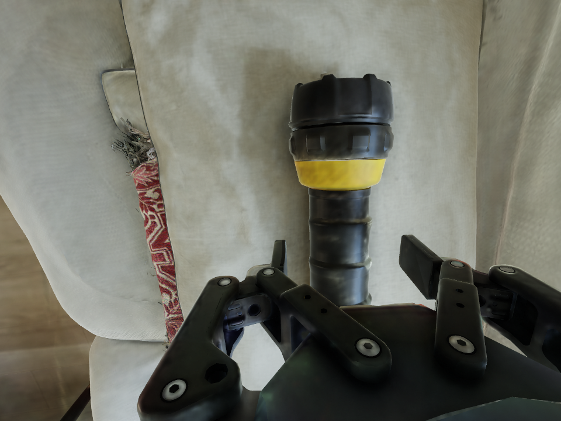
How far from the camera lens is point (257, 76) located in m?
0.189

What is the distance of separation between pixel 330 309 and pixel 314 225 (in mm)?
91

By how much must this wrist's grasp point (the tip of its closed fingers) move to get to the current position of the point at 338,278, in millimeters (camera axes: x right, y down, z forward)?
(-1, 22, -1)

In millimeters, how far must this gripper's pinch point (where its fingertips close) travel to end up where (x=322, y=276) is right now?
25

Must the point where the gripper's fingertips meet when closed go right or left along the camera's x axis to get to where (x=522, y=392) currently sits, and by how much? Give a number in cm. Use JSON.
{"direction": "right", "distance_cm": 1.9}

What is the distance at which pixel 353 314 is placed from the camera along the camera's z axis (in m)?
0.089

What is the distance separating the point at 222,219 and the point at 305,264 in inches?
3.06

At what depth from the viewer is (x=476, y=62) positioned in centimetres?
24.4

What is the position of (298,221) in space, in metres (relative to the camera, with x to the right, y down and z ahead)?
(0.015, 0.009, 0.203)

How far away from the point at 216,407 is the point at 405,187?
18.6cm

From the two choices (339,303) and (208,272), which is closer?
(339,303)

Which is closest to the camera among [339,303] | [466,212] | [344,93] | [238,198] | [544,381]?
[544,381]

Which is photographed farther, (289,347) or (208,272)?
(208,272)

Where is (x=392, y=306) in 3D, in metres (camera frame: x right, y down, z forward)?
(0.041, 0.036, 0.092)

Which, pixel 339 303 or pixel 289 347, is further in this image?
pixel 339 303

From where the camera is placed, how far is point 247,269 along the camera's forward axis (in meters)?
0.212

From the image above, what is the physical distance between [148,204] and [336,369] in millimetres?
282

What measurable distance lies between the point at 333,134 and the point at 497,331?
4.71 inches

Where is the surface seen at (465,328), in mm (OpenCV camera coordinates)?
(54, 34, 71)

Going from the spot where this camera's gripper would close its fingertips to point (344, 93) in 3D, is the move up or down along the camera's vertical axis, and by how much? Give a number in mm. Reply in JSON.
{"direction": "up", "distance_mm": 86}

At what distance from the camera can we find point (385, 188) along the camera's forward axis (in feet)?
0.631

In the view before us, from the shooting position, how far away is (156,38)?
7.81 inches

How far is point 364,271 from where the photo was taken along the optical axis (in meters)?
0.169

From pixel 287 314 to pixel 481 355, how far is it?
58 millimetres

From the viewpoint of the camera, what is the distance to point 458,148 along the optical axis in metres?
0.220

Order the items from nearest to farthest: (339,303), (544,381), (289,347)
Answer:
(544,381) < (289,347) < (339,303)

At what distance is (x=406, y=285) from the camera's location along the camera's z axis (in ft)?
0.686
